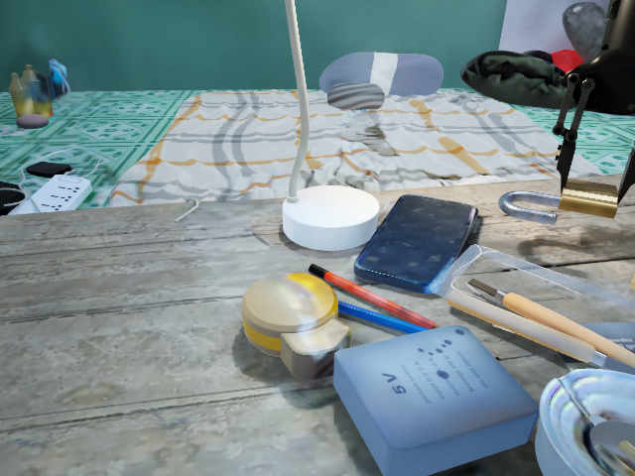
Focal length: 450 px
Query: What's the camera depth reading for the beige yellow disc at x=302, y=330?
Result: 0.297 m.
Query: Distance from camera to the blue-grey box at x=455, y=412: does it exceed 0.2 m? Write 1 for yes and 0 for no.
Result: 1
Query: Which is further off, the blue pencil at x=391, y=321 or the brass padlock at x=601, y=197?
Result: The brass padlock.
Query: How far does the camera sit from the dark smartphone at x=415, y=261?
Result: 0.398 m.
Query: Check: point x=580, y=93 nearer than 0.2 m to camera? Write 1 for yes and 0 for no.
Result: 0
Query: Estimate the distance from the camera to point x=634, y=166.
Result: 0.400 m.
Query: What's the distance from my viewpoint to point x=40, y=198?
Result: 1.156 m.
